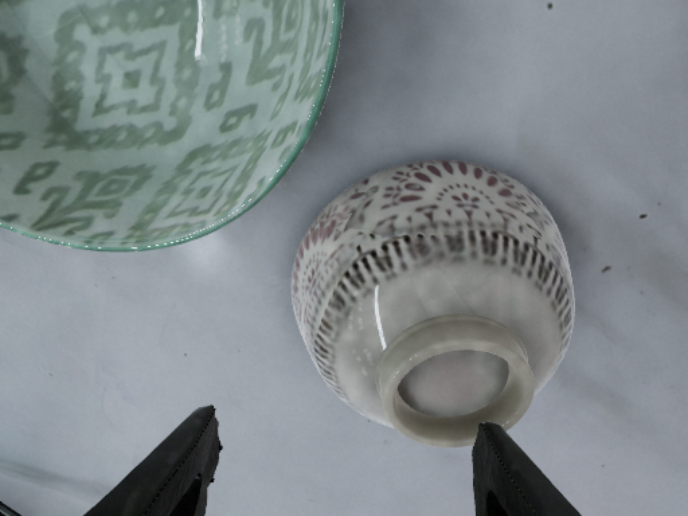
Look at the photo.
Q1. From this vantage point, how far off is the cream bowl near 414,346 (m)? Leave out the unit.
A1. 0.121

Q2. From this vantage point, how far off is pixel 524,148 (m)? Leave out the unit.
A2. 0.150

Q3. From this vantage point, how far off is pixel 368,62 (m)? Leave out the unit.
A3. 0.136

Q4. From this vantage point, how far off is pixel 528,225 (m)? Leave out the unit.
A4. 0.135

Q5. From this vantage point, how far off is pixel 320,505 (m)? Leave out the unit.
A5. 0.258

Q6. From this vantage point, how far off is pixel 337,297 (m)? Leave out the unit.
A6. 0.135

